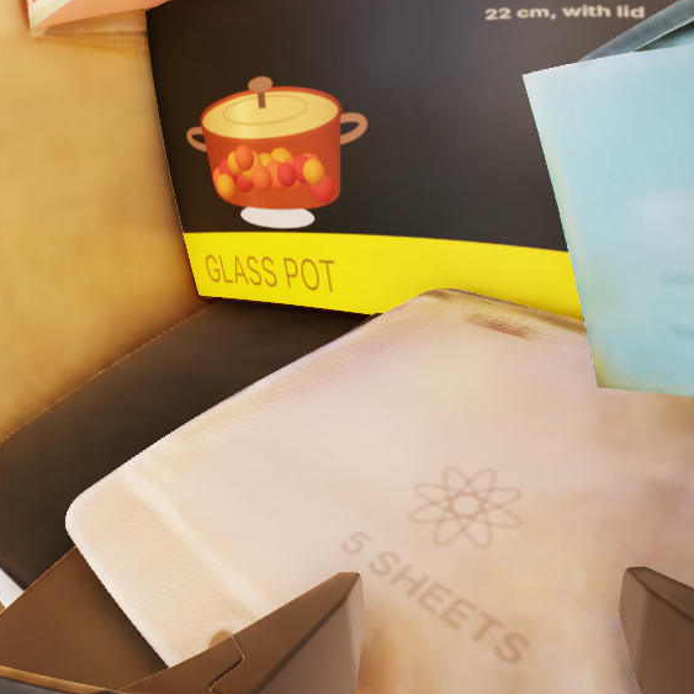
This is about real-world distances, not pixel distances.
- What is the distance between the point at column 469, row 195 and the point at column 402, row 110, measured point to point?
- 4.5 centimeters
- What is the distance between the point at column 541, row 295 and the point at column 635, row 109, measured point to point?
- 16.2 centimeters
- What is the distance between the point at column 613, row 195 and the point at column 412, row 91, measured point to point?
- 16.2 centimeters
